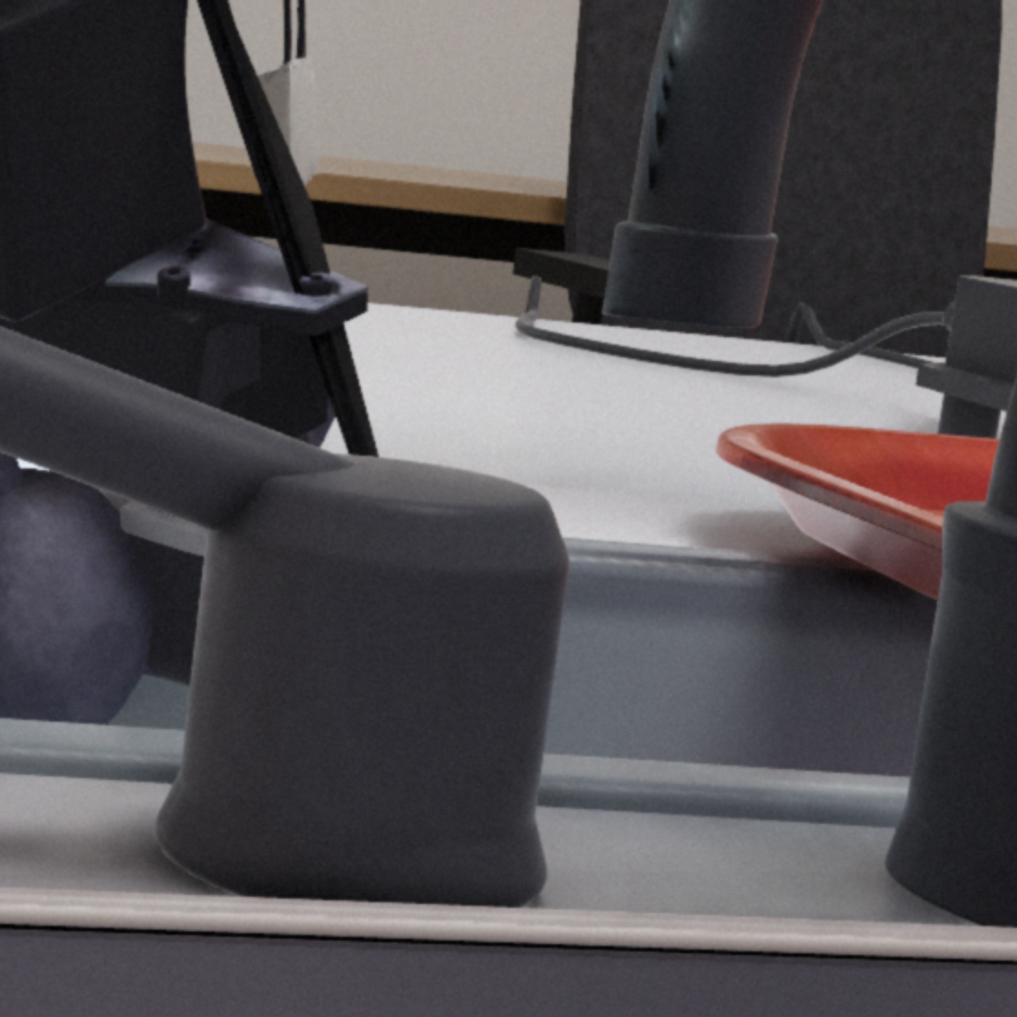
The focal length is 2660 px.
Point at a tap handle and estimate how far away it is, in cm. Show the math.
Location: (401, 596)
Edge pixels: (164, 852), (290, 437)
Size in the image = √((290 - 164)² + (852 - 437)²) = 434 px
True size ≈ 4.5 cm
Depth = focal length × true size / size in the image = 2660 × 4.5 / 434 = 27.6 cm
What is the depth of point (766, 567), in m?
0.496
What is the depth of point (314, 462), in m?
0.272
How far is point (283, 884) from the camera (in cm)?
26.5
